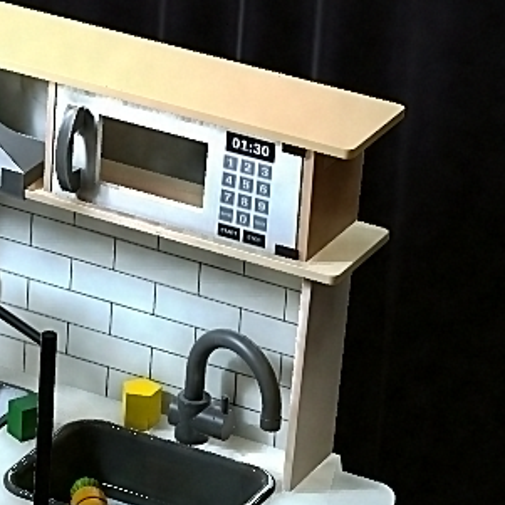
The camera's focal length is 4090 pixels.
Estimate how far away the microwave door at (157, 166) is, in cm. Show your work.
Physical span ≈ 25.5 cm
Edge pixels: (55, 139), (300, 204)
Span in the image = √((300 - 55)² + (204 - 139)²) = 253 px
Distance = focal length × physical span / span in the image = 4090 × 25.5 / 253 = 412.2 cm
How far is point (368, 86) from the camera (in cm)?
487.9
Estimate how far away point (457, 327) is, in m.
4.93
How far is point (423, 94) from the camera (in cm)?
480.9
